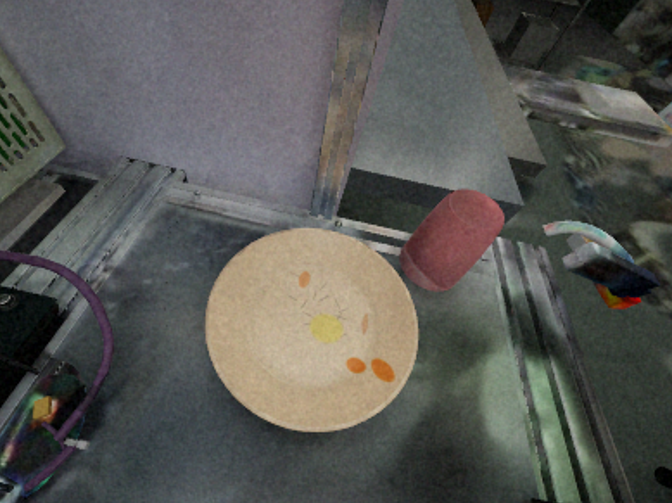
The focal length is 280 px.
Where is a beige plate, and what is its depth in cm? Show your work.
Pixel: (318, 353)
Endpoints: (205, 330), (418, 330)
Span in the image = 418 - 205 = 213 px
True span ≈ 19.4 cm
Distance from the camera = focal length × true span / span in the image = 280 × 19.4 / 213 = 25.5 cm
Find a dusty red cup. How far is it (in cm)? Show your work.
Pixel: (427, 254)
Endpoints: (414, 281), (488, 197)
Span in the image = √((488 - 414)² + (281 - 197)²) = 112 px
True span ≈ 11.4 cm
Distance from the camera = focal length × true span / span in the image = 280 × 11.4 / 112 = 28.5 cm
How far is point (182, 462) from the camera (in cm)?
21.8
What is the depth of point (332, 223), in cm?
37.3
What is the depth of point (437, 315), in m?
0.315
